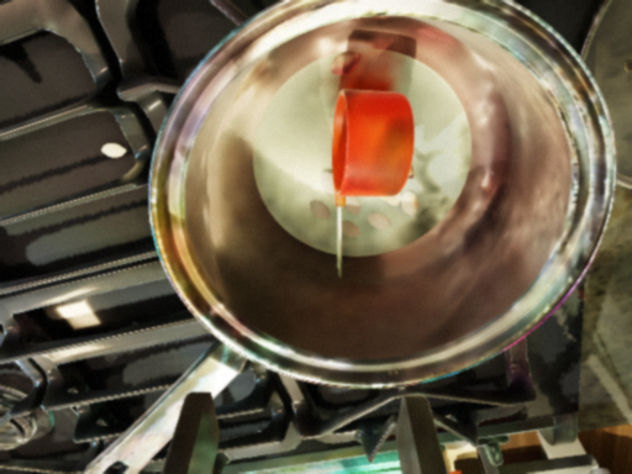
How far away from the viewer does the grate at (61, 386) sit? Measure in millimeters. 390 mm
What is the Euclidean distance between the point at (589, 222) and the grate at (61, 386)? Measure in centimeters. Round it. 44 cm
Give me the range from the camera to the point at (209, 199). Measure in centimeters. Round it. 21 cm
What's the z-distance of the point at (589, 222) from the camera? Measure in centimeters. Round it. 17 cm
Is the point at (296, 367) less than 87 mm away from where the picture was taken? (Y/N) N
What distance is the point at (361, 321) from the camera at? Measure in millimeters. 241 mm
